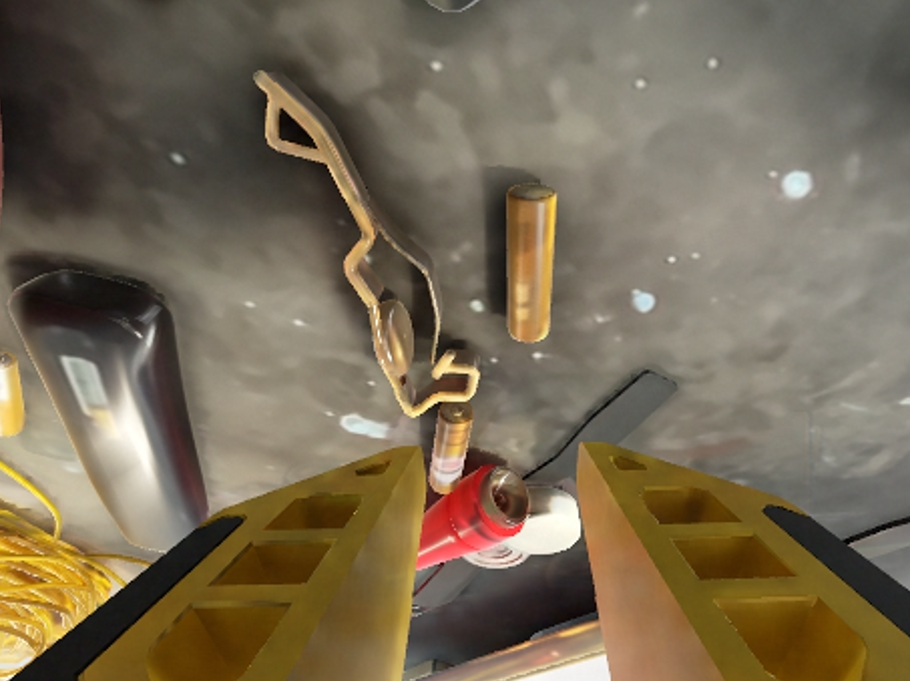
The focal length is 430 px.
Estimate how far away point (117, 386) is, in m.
0.152
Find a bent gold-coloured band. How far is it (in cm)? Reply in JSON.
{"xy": [394, 332], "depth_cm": 13.7}
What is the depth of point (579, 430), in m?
0.189
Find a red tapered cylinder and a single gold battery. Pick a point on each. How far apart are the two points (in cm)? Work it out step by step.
Red tapered cylinder: at (465, 515), depth: about 18.5 cm
Single gold battery: at (529, 320), depth: about 13.9 cm
Difference in the image plane: about 8.7 cm
Depth difference = 18.5 - 13.9 = 4.6 cm
Distance = sqrt(difference in the image plane^2 + depth difference^2) = sqrt(8.7^2 + 4.6^2) = 9.8 cm
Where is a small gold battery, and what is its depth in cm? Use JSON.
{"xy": [11, 412], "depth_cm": 18.0}
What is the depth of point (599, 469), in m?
0.076
